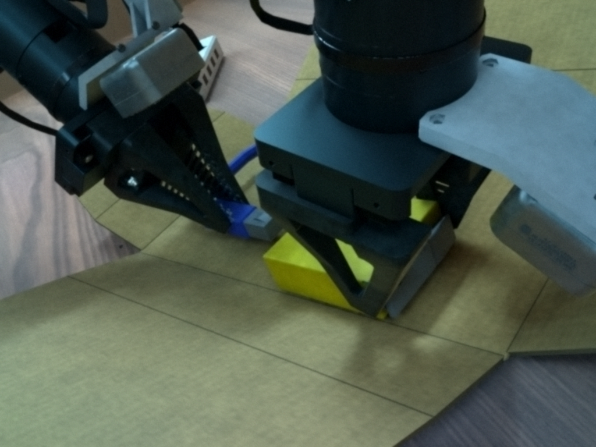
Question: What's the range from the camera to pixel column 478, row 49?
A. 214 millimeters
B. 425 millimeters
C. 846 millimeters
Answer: A. 214 millimeters

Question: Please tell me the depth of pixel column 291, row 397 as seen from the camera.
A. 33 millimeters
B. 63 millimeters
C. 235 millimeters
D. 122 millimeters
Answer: C. 235 millimeters

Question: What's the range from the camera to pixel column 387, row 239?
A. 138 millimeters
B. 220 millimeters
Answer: B. 220 millimeters

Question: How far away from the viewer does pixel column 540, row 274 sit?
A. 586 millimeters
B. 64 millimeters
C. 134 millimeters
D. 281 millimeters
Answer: D. 281 millimeters

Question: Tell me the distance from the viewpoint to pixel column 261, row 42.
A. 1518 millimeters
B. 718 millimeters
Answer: B. 718 millimeters

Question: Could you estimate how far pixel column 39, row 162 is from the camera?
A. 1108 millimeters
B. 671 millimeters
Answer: B. 671 millimeters

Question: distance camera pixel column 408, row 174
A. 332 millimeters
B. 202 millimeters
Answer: B. 202 millimeters

